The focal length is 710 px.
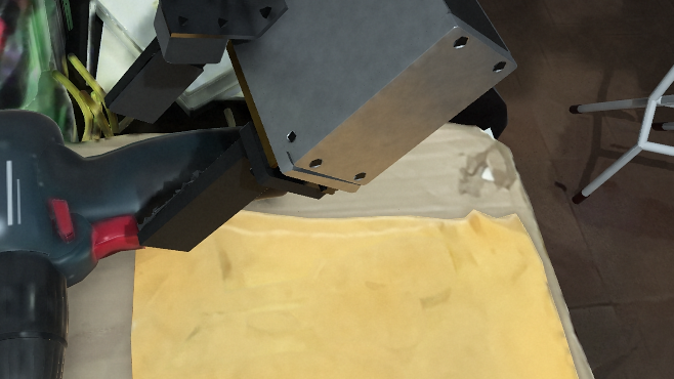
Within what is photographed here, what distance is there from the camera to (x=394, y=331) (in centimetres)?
42.3

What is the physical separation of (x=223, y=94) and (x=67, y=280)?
0.291 meters

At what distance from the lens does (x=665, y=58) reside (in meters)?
1.865

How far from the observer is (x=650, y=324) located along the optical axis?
1.426m

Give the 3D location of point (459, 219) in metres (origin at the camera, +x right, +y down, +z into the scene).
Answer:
(0.080, 0.020, 0.474)

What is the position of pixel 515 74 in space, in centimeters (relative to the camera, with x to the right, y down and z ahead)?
(43.3, -28.0, 174.8)

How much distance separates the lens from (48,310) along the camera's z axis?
1.170 feet

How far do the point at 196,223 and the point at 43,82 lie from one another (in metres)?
0.287

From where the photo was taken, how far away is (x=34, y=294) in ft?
1.164

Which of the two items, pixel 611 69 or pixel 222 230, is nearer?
pixel 222 230

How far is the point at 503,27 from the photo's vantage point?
1835 mm

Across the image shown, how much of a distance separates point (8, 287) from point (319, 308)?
171mm

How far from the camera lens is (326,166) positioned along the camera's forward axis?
0.266 m

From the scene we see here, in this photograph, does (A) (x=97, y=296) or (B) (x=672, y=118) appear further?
(B) (x=672, y=118)

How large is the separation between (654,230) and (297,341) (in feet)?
4.398

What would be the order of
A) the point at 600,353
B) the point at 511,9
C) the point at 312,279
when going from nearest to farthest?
the point at 312,279 < the point at 600,353 < the point at 511,9

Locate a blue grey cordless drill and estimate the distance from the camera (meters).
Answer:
(45, 241), 0.373 meters

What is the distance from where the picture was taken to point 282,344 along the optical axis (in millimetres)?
407
